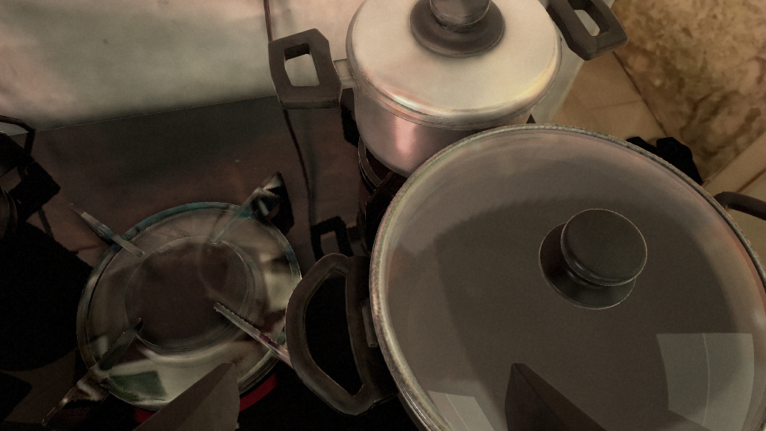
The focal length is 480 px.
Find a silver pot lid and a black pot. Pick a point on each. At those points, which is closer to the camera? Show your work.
Silver pot lid: at (432, 50), depth ≈ 35.1 cm
Black pot: at (377, 378), depth ≈ 26.0 cm
Depths: 26.0 < 35.1
Answer: black pot
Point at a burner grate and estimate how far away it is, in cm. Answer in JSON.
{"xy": [83, 397], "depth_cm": 35.1}
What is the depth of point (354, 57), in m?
0.369
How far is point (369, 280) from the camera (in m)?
0.279
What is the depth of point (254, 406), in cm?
38.6
